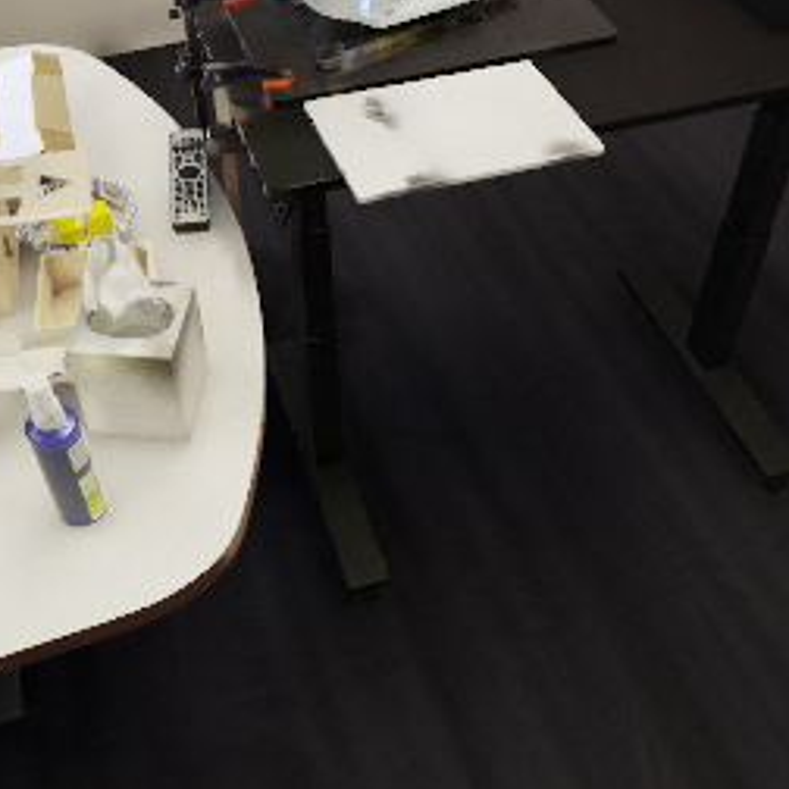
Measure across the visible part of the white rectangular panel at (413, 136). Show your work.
Real size ≈ 28.9 cm
Edge pixels: (328, 153), (566, 106)
Size in the image = √((566 - 328)² + (153 - 106)²) = 243 px
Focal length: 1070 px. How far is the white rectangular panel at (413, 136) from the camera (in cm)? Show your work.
Distance = focal length × real size / size in the image = 1070 × 28.9 / 243 = 127.3 cm
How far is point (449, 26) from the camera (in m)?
1.36
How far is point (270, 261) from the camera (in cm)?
246.7
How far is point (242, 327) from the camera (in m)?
1.25
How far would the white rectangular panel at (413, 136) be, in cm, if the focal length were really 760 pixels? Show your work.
Distance = focal length × real size / size in the image = 760 × 28.9 / 243 = 90.4 cm
